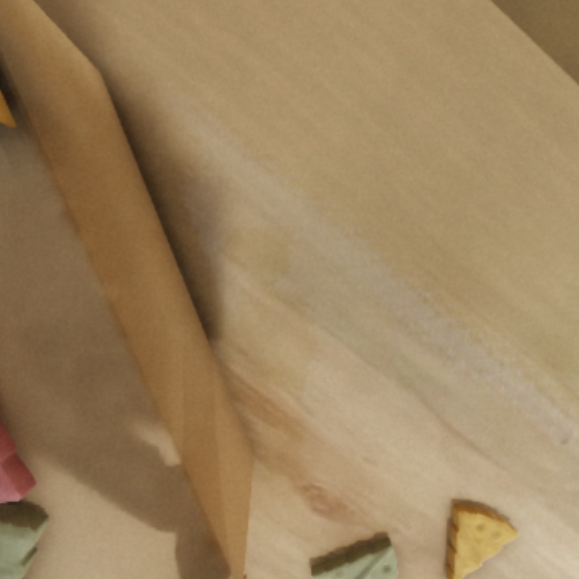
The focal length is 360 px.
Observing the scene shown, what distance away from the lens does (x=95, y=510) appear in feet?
0.330

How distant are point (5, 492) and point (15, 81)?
10.8cm

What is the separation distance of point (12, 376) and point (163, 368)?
4.2 cm

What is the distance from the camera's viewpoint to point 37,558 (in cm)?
10.1

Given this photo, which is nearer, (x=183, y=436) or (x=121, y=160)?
(x=183, y=436)

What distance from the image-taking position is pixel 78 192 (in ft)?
0.339

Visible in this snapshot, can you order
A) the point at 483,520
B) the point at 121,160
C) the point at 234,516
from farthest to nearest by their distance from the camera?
the point at 483,520, the point at 121,160, the point at 234,516

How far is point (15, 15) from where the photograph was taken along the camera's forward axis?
0.355ft

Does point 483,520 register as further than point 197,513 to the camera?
Yes

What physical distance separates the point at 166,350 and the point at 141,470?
0.130ft

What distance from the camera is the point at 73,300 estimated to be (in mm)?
96

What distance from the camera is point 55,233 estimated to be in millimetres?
94

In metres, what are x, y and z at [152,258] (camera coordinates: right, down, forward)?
(-0.056, -0.011, 0.146)

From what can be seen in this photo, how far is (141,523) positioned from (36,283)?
78mm

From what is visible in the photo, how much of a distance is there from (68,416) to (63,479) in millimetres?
21

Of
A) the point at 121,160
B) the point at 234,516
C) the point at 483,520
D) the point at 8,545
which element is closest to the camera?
the point at 8,545

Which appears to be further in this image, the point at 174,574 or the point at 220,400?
the point at 220,400

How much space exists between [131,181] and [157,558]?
14.4 centimetres

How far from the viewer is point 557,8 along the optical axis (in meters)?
0.171

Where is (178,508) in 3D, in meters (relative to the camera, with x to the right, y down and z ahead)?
(-0.034, 0.068, 0.102)

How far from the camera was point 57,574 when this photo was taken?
0.333 ft

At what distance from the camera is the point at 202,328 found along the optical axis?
182 mm

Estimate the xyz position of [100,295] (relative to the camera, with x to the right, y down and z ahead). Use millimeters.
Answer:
(-52, 2, 96)
